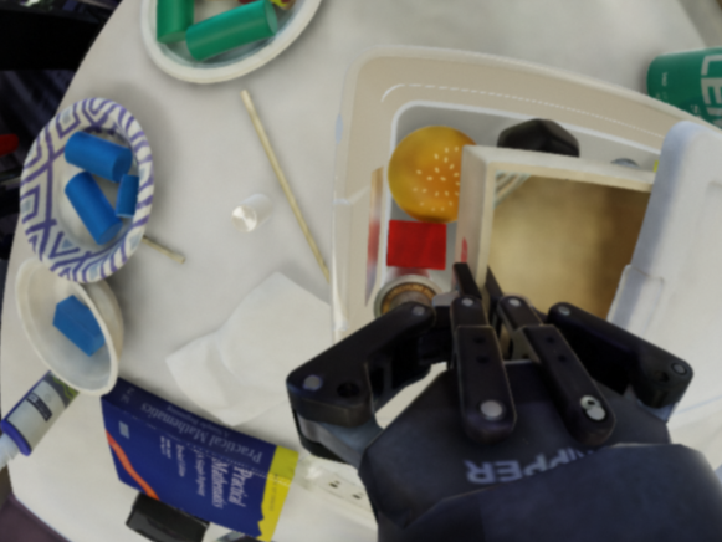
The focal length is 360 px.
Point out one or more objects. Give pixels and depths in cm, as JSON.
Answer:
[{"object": "green cylinder", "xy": [237, 27], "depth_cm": 19.4}, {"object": "blue textbook", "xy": [169, 449], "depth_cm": 33.6}, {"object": "white bin lid", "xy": [713, 271], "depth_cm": 12.3}, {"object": "blue cylinder", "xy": [82, 157], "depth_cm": 22.6}]

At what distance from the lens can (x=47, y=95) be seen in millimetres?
915

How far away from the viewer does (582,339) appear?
0.11m

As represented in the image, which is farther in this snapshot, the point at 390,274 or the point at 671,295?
the point at 390,274

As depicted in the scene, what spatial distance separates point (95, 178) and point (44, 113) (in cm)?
133.5

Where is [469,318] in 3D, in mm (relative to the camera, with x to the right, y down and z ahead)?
(35, 16, 114)

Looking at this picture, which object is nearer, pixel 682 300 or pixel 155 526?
pixel 682 300

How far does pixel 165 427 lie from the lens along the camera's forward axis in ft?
1.09

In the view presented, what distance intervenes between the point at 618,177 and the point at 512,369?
9.3 centimetres

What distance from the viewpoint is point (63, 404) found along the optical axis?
0.32 m

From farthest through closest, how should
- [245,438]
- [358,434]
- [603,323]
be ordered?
[245,438]
[603,323]
[358,434]

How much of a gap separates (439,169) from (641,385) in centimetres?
18.3

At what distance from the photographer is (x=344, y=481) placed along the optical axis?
39.2cm

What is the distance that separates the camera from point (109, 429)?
34.0cm

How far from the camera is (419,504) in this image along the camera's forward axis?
5.8cm

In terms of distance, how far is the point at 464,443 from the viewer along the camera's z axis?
0.07 m

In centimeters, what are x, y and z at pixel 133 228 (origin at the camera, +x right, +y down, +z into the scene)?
(-17.4, -3.4, 23.9)

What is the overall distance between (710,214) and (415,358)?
0.503 ft
